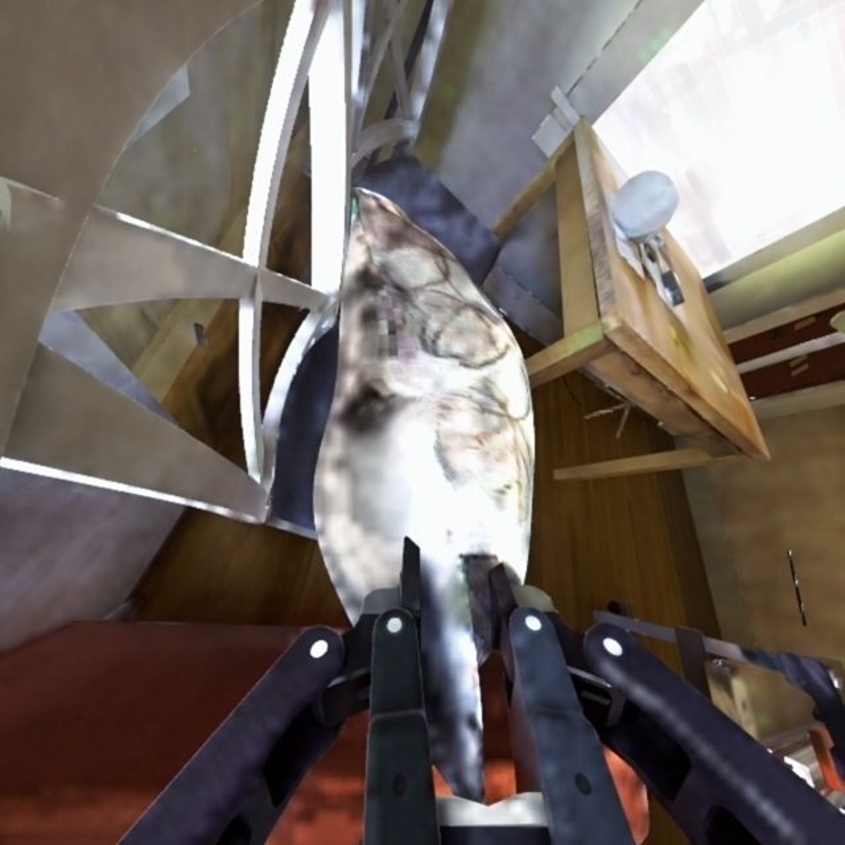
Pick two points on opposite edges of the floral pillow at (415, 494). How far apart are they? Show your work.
True size ~ 12.3 cm
Edge pixels: (314, 482), (532, 510)
Apparent size = sqrt((532 - 314)**2 + (510 - 482)**2) = 220 px
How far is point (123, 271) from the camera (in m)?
0.09
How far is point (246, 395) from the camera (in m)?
0.26
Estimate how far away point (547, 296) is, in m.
1.53
